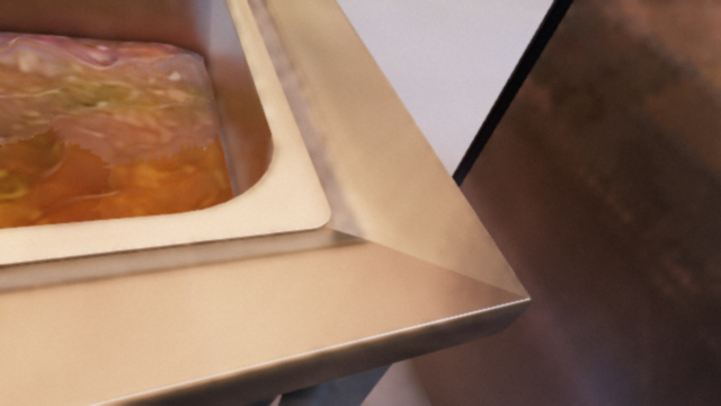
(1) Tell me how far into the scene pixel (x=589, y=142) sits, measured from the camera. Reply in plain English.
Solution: Looks like 19.7 inches.
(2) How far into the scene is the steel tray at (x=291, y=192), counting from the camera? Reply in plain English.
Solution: Maybe 7.4 inches.
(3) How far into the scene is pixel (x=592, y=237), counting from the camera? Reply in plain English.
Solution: 19.9 inches, roughly.
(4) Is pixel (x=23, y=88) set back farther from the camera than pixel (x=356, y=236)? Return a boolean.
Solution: True
